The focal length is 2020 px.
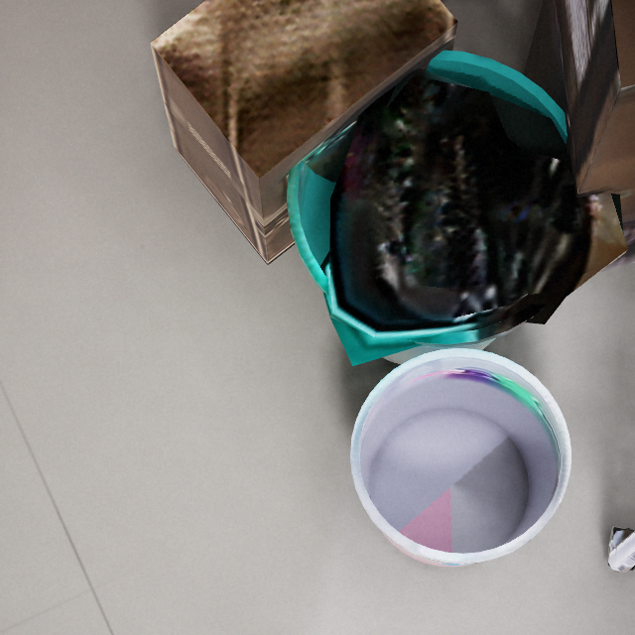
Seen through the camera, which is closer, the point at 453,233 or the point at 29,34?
the point at 453,233

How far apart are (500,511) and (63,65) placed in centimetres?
59.7

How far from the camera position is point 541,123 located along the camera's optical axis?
1681mm

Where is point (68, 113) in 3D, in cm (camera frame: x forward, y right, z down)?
(193.8, -23.8, -19.5)

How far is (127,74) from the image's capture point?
194.7 cm

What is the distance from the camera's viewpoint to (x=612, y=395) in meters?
1.871

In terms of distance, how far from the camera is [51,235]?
6.265 ft

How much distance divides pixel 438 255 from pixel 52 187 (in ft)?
1.525

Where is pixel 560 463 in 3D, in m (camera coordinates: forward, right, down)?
(1.685, 0.202, 0.122)

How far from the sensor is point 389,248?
1.629 metres

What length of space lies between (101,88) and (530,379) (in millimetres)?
535

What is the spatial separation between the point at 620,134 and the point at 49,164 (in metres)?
0.632

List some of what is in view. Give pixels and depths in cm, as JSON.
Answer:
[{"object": "teal waste bin", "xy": [482, 256], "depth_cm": 162.5}]

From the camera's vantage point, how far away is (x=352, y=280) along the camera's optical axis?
1632mm

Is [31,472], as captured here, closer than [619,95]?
No

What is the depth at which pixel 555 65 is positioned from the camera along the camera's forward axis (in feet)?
5.622

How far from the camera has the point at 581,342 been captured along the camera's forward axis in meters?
1.883

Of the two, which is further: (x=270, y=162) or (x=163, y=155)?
(x=163, y=155)
